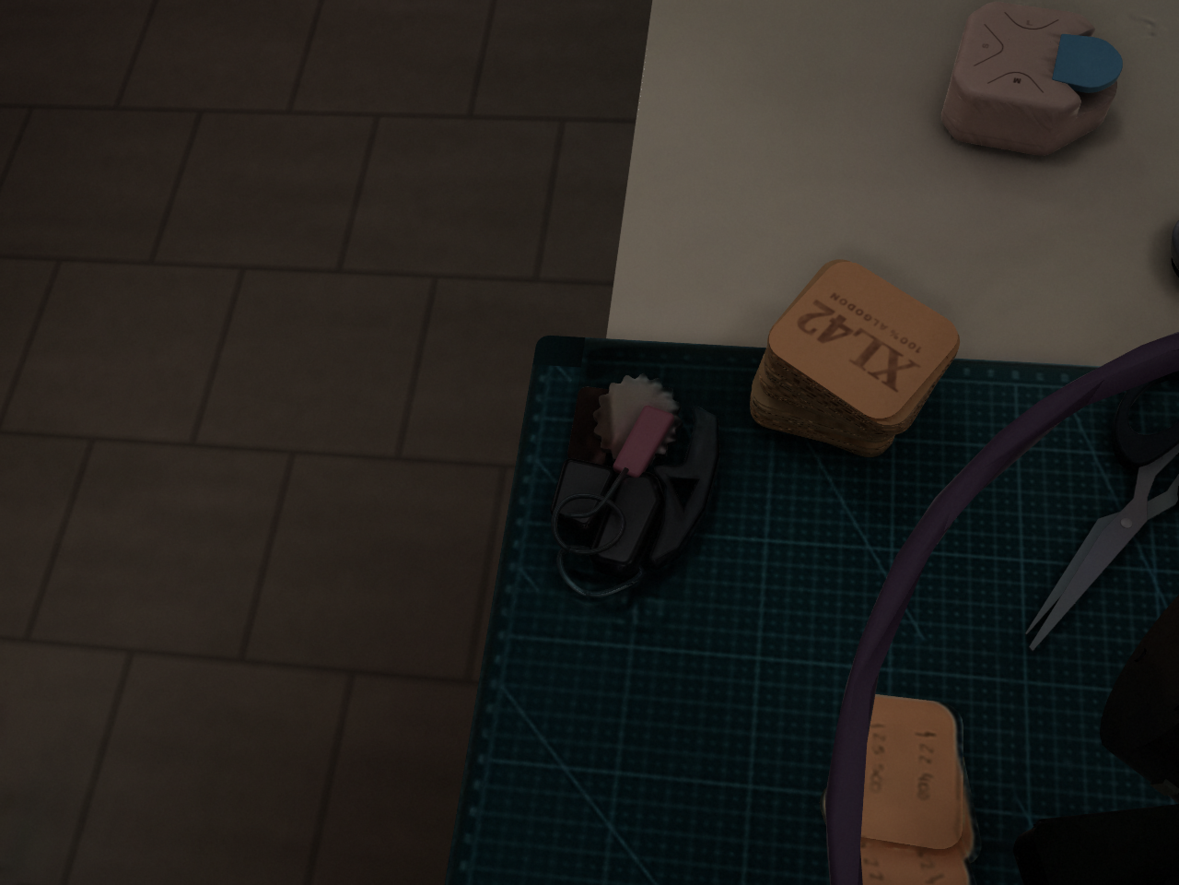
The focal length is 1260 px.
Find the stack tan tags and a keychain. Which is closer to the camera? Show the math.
Stack tan tags: pixel (848, 345), depth ≈ 48.8 cm
Keychain: pixel (626, 416), depth ≈ 53.7 cm
Depths: 48.8 < 53.7
Closer to the camera: stack tan tags
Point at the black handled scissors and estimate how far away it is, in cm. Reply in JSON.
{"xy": [1158, 447], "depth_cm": 50.6}
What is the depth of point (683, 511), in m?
0.514
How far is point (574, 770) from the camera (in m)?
0.482
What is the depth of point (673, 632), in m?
0.502
